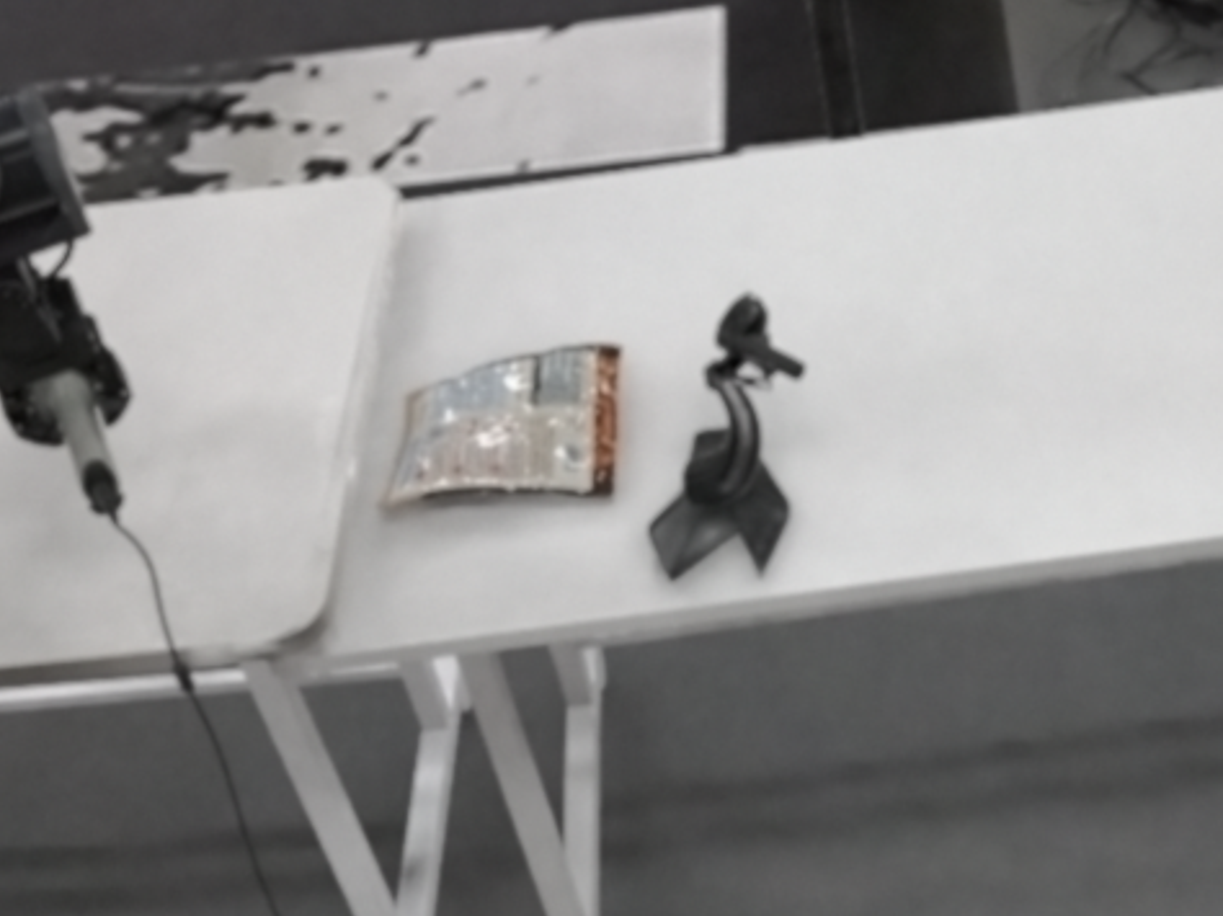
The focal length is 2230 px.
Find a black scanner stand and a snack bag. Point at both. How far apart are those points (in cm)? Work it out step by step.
Black scanner stand: pixel (695, 519), depth ≈ 181.7 cm
Snack bag: pixel (519, 450), depth ≈ 188.7 cm
Offset across the image ≈ 16.2 cm
Depth offset = 188.7 - 181.7 = 7.0 cm
Distance = √(offset across the image² + depth offset²) = √(16.2² + 7.0²) = 17.6 cm
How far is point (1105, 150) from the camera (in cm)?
215.4
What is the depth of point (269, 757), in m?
2.64
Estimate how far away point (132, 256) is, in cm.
213.5
